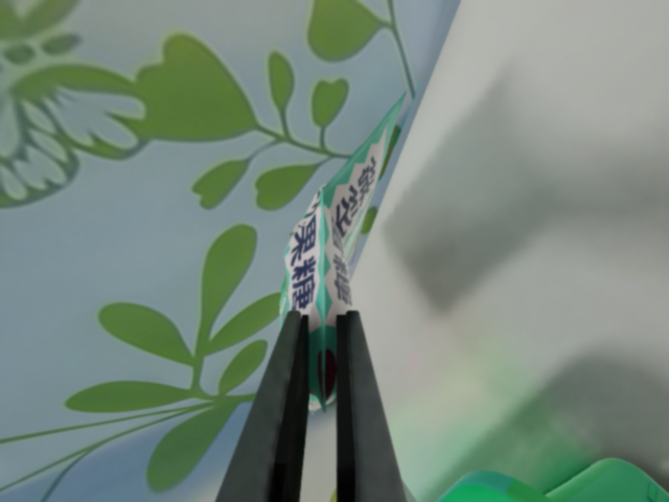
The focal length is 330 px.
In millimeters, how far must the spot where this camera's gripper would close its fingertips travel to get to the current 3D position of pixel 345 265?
36

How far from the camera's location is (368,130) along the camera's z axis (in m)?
0.231

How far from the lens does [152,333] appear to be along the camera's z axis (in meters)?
0.237

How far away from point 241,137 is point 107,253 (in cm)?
9.7

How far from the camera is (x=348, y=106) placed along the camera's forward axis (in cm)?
20.6

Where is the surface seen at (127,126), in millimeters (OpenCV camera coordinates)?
(-89, -54, 143)

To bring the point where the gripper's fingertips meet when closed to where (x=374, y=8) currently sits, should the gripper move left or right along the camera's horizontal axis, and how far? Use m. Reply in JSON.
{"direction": "right", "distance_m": 0.025}

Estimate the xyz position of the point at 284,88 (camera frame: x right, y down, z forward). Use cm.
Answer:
(-2.6, -8.5, 17.2)

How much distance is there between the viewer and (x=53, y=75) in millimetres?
121

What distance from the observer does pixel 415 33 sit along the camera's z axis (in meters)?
0.204

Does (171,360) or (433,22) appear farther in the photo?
(171,360)

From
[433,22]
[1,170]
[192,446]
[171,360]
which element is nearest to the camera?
[1,170]

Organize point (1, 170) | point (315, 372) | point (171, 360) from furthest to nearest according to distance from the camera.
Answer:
point (171, 360)
point (1, 170)
point (315, 372)

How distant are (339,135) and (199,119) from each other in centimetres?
9.2

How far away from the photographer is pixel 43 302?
178 millimetres

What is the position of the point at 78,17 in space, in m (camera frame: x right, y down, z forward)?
(-0.088, -0.081, 0.115)

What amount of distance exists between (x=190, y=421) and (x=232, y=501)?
344 millimetres

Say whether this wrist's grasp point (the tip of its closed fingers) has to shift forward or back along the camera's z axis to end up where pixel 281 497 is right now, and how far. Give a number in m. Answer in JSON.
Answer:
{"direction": "back", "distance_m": 0.053}

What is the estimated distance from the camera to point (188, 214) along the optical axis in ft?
0.635

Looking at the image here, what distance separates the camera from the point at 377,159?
15.1 cm

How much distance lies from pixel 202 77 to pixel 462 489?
20.5 centimetres

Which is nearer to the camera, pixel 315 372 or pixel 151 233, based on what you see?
pixel 315 372

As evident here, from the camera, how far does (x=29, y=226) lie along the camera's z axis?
0.150m

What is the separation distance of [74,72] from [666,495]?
315mm

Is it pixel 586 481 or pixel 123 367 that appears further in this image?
pixel 123 367

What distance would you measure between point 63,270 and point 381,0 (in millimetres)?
219

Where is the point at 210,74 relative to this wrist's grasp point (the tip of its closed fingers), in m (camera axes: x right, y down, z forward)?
(-0.052, -0.111, 0.040)
